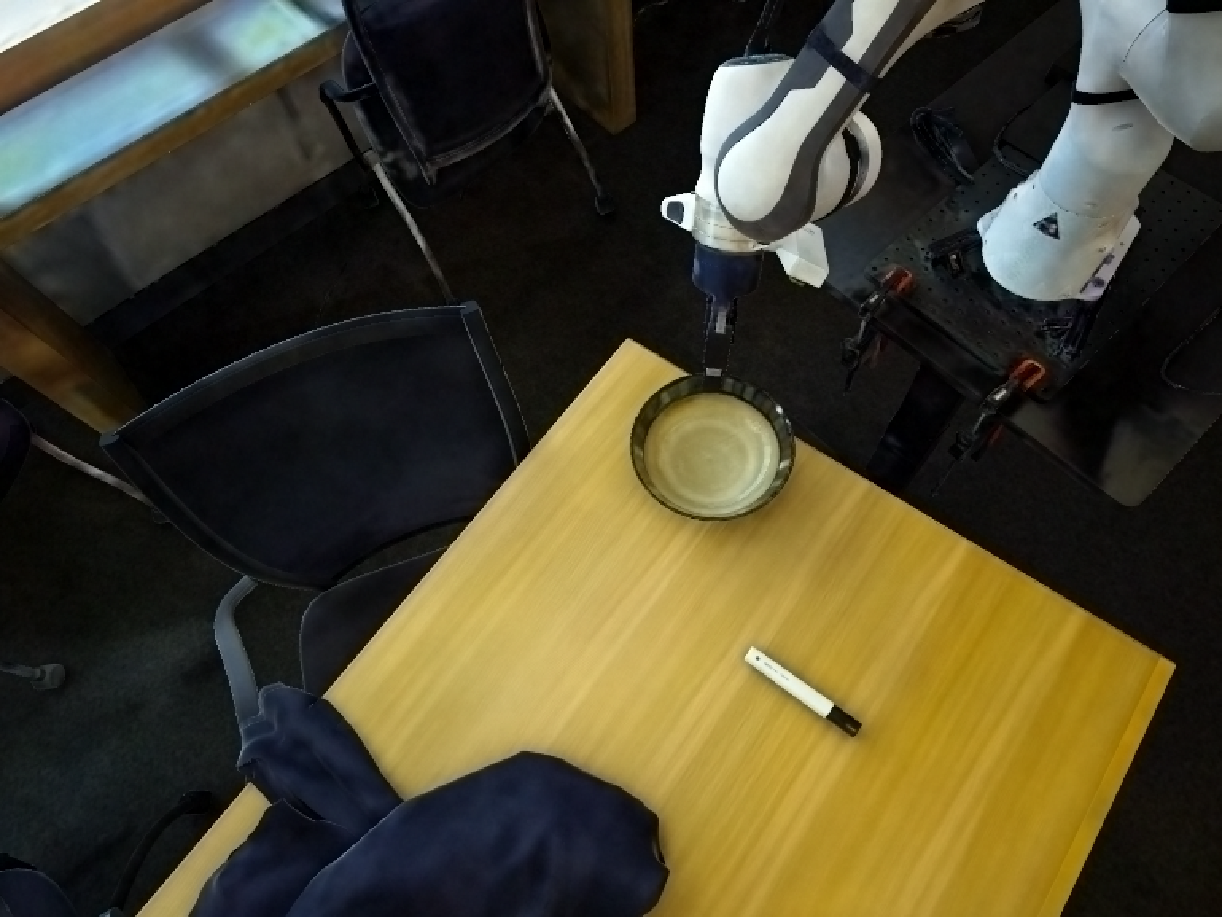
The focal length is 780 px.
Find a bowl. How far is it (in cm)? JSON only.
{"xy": [732, 440], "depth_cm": 100.6}
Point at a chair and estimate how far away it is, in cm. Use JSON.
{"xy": [459, 104], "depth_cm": 159.6}
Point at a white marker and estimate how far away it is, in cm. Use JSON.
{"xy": [777, 674], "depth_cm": 87.7}
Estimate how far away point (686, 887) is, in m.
0.811
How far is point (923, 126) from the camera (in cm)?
121.6
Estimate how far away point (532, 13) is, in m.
1.609
